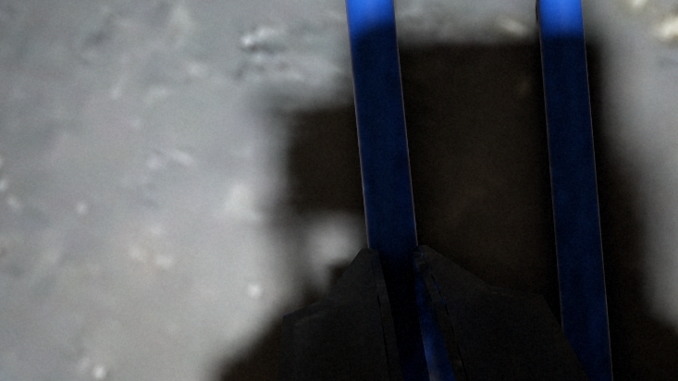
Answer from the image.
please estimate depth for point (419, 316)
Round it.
~12 cm
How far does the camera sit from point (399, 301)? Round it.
~13 cm
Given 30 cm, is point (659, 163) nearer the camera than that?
yes
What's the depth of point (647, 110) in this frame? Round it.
~15 cm
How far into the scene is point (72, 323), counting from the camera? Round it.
~16 cm
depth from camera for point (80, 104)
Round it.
~17 cm
